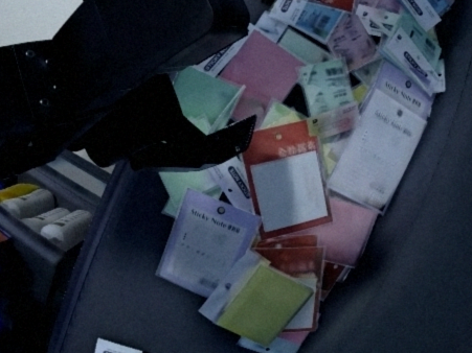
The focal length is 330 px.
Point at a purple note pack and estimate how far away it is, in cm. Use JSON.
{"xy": [207, 231], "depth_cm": 36.3}
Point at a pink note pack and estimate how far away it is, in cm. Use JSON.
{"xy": [344, 236], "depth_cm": 37.2}
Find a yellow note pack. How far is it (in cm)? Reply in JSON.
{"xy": [240, 311], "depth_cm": 35.3}
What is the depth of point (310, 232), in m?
0.370
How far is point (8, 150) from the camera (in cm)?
12.9
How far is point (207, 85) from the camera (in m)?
0.372
